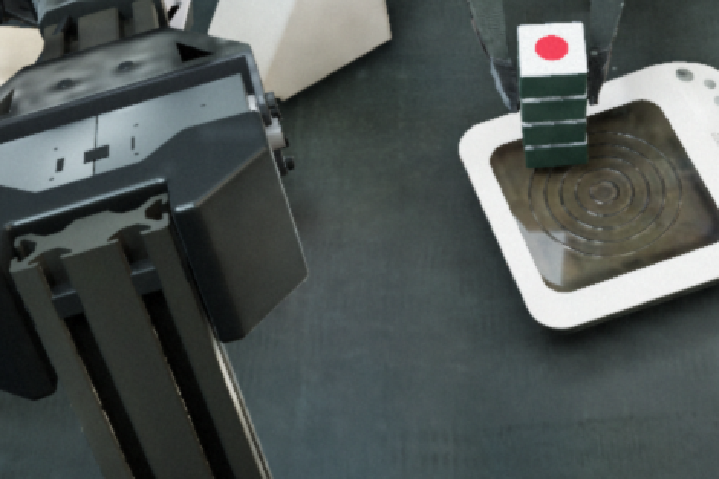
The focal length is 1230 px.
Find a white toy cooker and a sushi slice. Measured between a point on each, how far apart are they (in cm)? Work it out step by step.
White toy cooker: pixel (592, 227), depth ≈ 73.1 cm
Sushi slice: pixel (528, 109), depth ≈ 69.9 cm
Offset across the image ≈ 8.0 cm
Depth offset = 73.1 - 69.9 = 3.2 cm
Distance = √(offset across the image² + depth offset²) = √(8.0² + 3.2²) = 8.6 cm
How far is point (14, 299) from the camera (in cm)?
30.0
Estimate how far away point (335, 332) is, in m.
0.757
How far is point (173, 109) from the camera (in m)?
0.356
